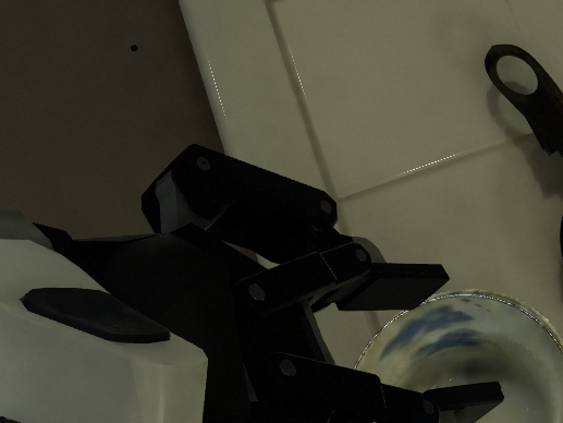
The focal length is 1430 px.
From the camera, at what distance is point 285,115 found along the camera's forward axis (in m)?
0.69

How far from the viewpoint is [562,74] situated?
0.68 metres

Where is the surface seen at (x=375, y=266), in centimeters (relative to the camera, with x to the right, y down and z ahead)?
(3.1, 1.8, 46.6)

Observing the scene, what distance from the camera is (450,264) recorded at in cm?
65.9

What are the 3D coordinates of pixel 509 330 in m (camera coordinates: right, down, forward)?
(0.093, 0.049, 0.576)

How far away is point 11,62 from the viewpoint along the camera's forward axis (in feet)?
5.75

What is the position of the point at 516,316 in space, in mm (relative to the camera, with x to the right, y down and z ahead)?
(93, 41, 556)

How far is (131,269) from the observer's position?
1.236ft

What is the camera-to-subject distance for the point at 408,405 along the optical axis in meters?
0.43

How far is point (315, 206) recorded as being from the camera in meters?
0.46

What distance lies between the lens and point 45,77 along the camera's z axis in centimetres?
174.0

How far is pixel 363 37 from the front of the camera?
0.70m
